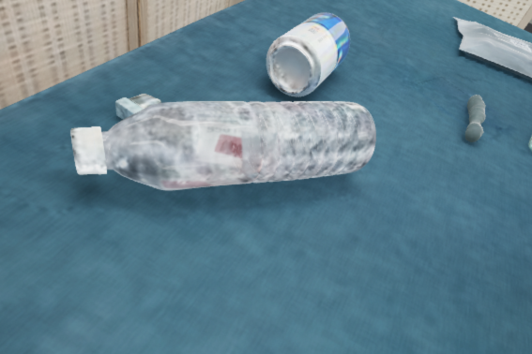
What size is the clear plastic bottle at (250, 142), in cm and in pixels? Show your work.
True span ≈ 20.8 cm
Edge pixels: (104, 149), (376, 137)
Span in pixels = √((376 − 104)² + (149 − 137)²) = 272 px
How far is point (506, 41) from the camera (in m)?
0.71
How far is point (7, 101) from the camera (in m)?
0.63
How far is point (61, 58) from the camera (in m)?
0.68
